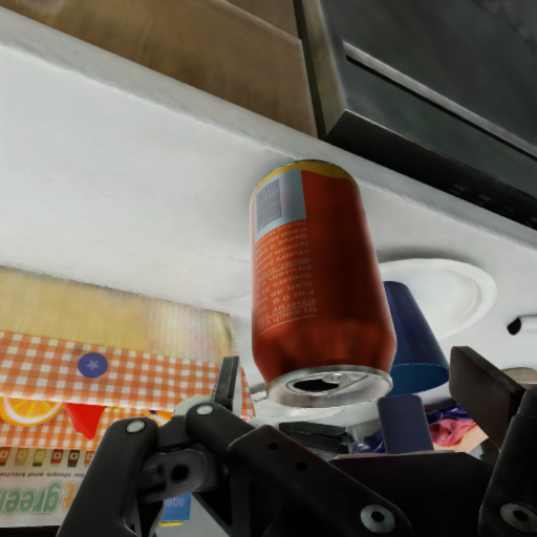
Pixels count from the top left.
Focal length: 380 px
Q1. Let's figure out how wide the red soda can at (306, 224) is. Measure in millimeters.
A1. around 61 millimetres

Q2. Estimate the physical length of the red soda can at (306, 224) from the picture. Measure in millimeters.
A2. around 126 millimetres

